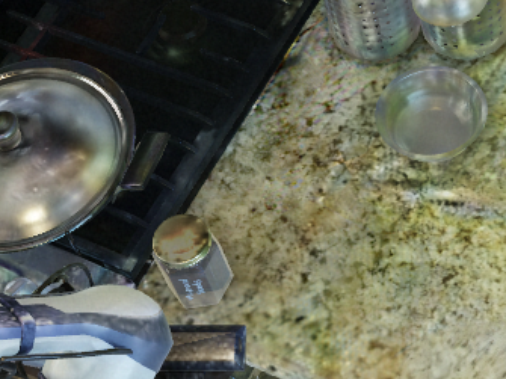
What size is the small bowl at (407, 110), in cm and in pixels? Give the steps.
Real size ≈ 13.8 cm
Edges: (374, 114), (487, 114)
Apparent size = 487 − 374 = 113 px
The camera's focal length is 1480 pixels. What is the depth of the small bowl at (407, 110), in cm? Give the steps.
Distance = focal length × real size ÷ apparent size = 1480 × 13.8 ÷ 113 = 180.7 cm
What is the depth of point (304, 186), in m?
1.818
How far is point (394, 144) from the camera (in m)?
1.809
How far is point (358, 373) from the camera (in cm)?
167.3
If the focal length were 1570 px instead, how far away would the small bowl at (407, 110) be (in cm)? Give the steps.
Distance = focal length × real size ÷ apparent size = 1570 × 13.8 ÷ 113 = 191.7 cm
